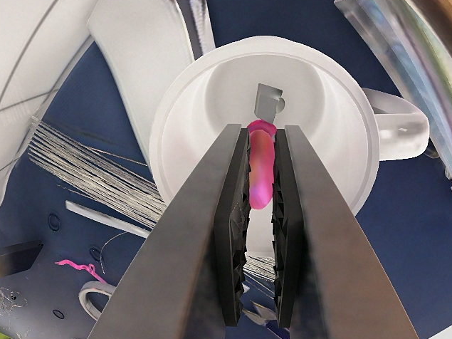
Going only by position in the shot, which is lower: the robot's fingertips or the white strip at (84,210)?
The white strip at (84,210)
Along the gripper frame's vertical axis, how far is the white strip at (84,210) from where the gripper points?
3.4 in down
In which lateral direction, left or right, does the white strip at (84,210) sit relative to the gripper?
Left
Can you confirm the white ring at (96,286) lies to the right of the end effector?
Nope
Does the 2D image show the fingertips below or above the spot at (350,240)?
Above
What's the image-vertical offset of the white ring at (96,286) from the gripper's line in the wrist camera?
7.4 in down
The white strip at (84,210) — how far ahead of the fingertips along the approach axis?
4.3 in
